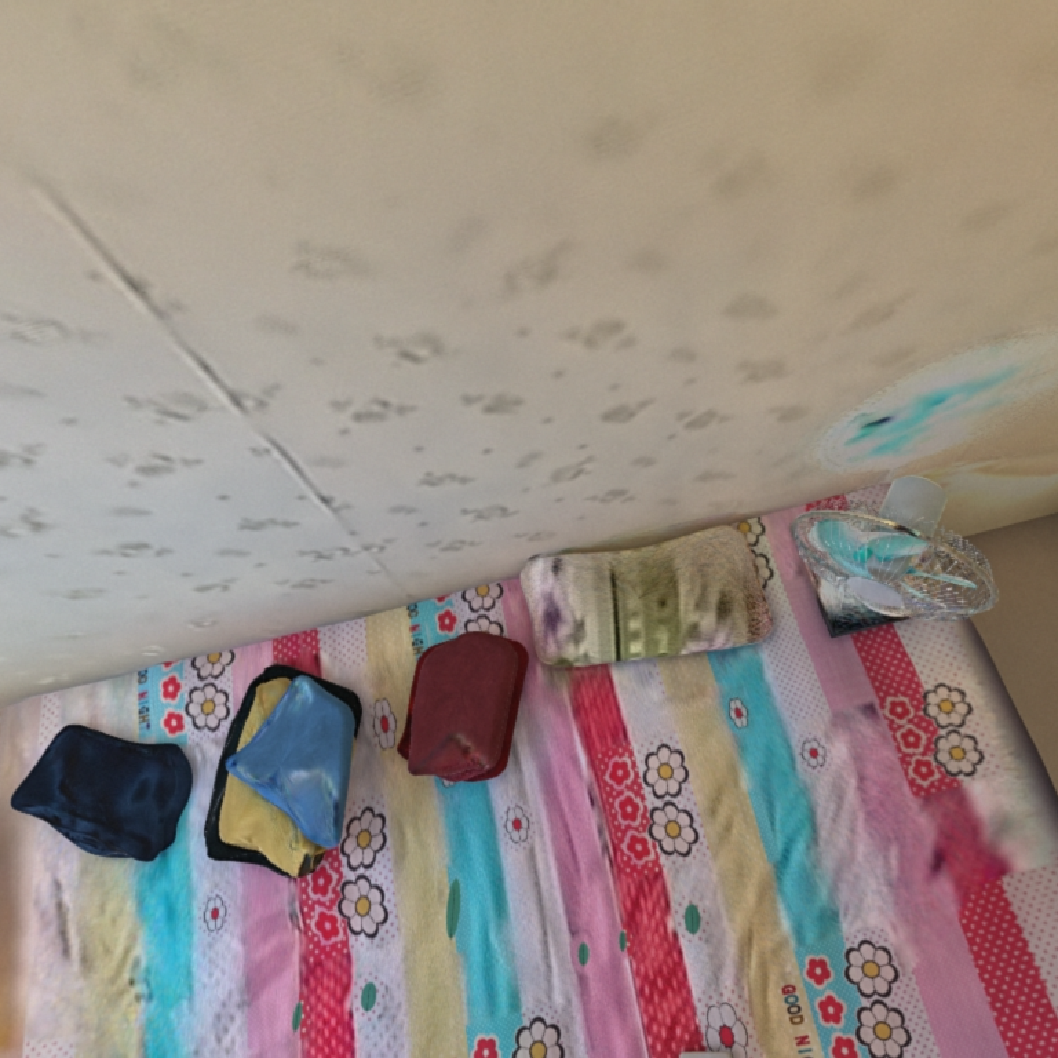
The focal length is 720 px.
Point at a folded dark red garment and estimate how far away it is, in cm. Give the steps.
Position in the image: (475, 690)
Opposite edges: (447, 780), (476, 631)
Apparent size = √((476 - 447)² + (780 - 631)²) = 152 px
Physical size ≈ 28.6 cm
Distance from the camera = focal length × physical size / apparent size = 720 × 28.6 / 152 = 135.5 cm
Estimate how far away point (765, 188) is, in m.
0.761
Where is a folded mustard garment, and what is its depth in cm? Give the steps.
Position in the image: (248, 810)
Opposite edges: (223, 804), (316, 867)
Apparent size = √((316 - 223)² + (867 - 804)²) = 112 px
Physical size ≈ 21.3 cm
Distance from the camera = focal length × physical size / apparent size = 720 × 21.3 / 112 = 136.9 cm
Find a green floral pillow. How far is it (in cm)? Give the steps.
Position in the image: (590, 604)
Opposite edges: (531, 620), (758, 581)
Apparent size = √((758 - 531)² + (620 - 581)²) = 230 px
Physical size ≈ 48.0 cm
Distance from the camera = focal length × physical size / apparent size = 720 × 48.0 / 230 = 150.3 cm
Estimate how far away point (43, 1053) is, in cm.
128.6
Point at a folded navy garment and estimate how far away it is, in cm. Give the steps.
Position in the image: (92, 790)
Opposite edges: (26, 778), (184, 809)
Apparent size = √((184 - 26)² + (809 - 778)²) = 161 px
Physical size ≈ 31.1 cm
Distance from the camera = focal length × physical size / apparent size = 720 × 31.1 / 161 = 139.1 cm
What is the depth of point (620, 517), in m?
1.424
